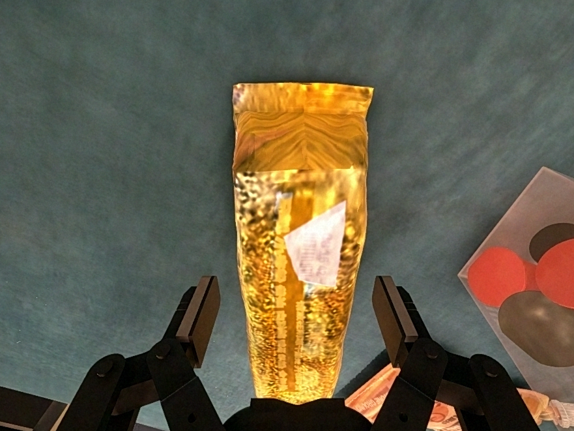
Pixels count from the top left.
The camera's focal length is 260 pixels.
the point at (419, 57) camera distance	11.2 centimeters
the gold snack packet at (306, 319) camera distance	12.3 centimeters
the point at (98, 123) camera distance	13.2 centimeters
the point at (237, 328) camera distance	20.8 centimeters
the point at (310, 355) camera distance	13.6 centimeters
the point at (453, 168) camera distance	13.7 centimeters
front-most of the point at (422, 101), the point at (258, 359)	the point at (422, 101)
